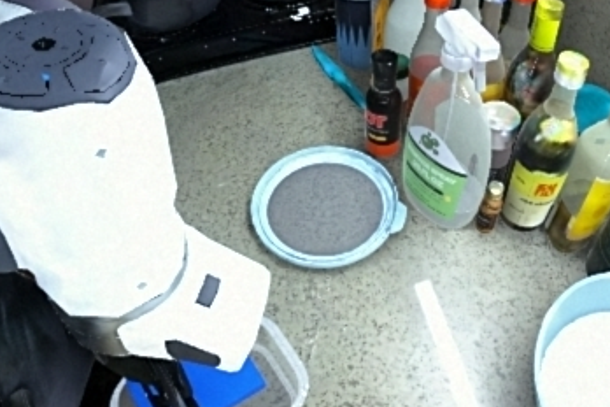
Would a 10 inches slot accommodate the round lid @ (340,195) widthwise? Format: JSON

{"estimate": true}

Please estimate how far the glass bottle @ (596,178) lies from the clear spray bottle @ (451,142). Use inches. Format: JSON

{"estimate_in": 6.3}

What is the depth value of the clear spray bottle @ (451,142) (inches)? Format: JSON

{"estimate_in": 20.4}

